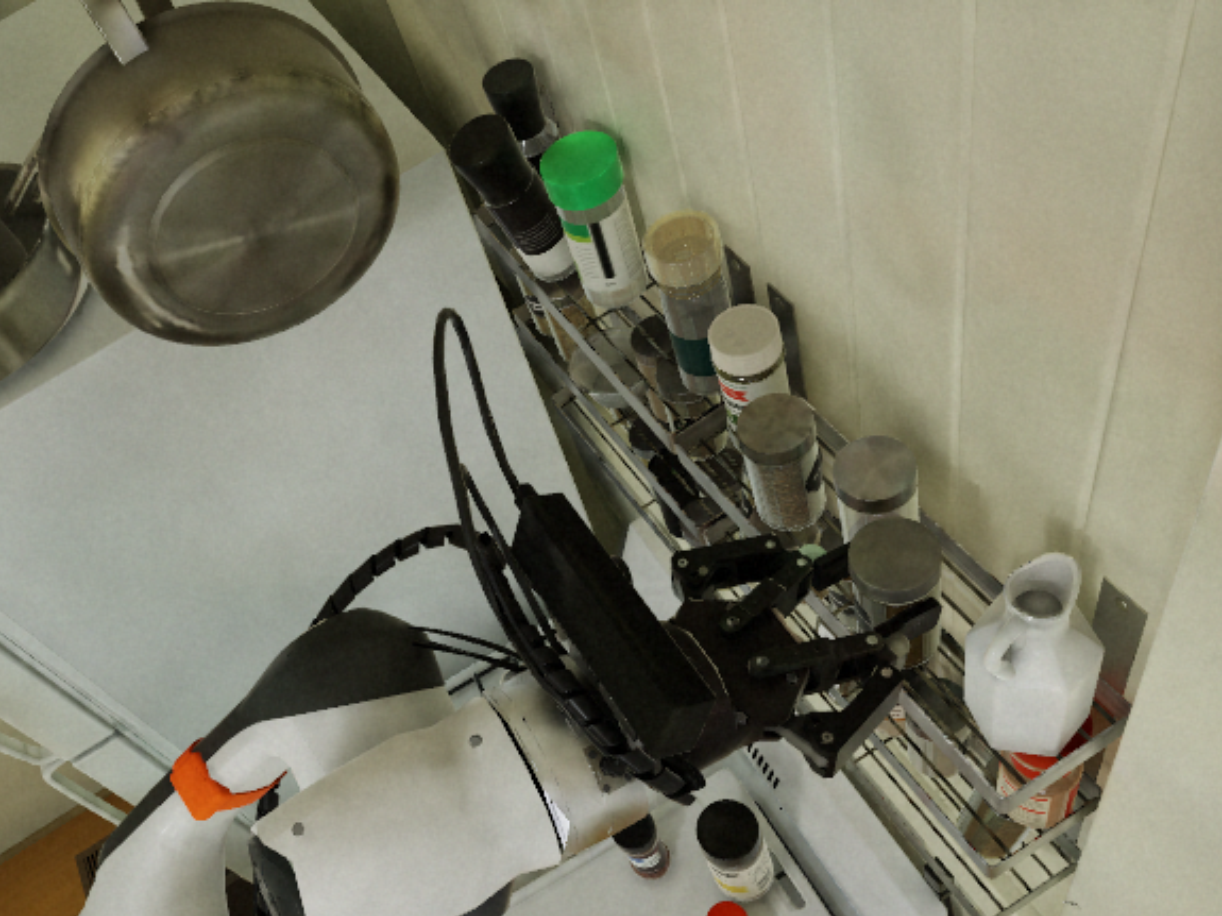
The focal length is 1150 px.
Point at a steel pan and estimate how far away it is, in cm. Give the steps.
Location: (241, 164)
Opposite edges: (38, 173), (399, 173)
Apparent span = 399 − 38 = 361 px
Actual span ≈ 25.0 cm
Distance from the camera = focal length × actual span ÷ apparent span = 1150 × 25.0 ÷ 361 = 79.6 cm
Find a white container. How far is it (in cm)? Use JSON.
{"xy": [1050, 653], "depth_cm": 54.1}
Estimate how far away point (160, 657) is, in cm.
137.5
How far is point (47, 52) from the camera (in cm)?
141.2
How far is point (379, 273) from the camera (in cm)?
114.1
